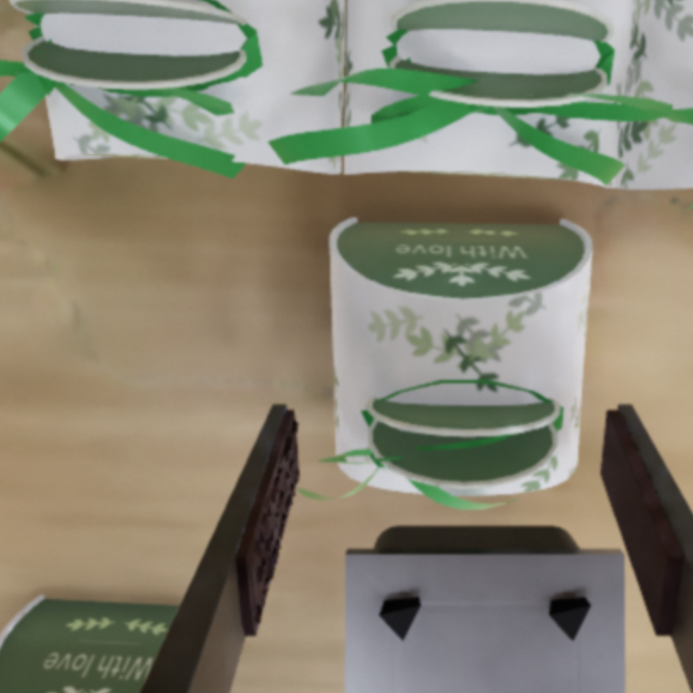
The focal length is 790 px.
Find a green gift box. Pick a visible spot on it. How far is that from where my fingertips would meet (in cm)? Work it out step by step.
Where the fingertips would meet: pixel (452, 442), depth ≈ 19.6 cm
Green gift box: pixel (456, 324), depth ≈ 18.5 cm
Ahead = object depth − fingertip depth = 18.5 − 19.6 = -1.1 cm
Right of the fingertips ≈ 0.1 cm
Down from the fingertips ≈ -3.0 cm
Straight-line distance = √(ahead² + right² + down²) = √((-1.1)² + 0.1² + (-3.0)²) = 3.2 cm
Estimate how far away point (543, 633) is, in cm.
7.6
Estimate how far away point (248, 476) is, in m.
0.164
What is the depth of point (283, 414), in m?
0.188
